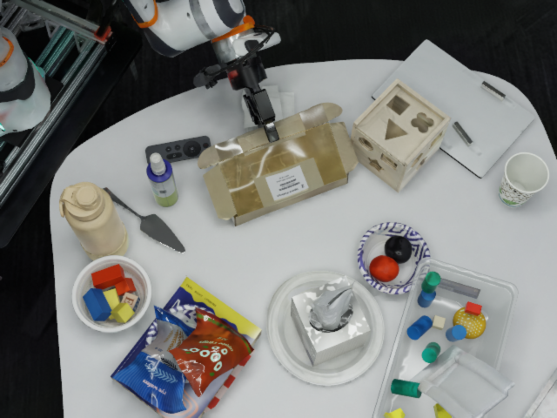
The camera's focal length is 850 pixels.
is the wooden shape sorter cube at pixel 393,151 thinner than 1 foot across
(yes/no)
Yes

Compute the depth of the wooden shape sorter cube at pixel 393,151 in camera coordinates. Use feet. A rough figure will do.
Approx. 6 feet

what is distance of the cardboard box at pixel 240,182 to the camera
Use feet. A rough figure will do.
Approx. 6 feet

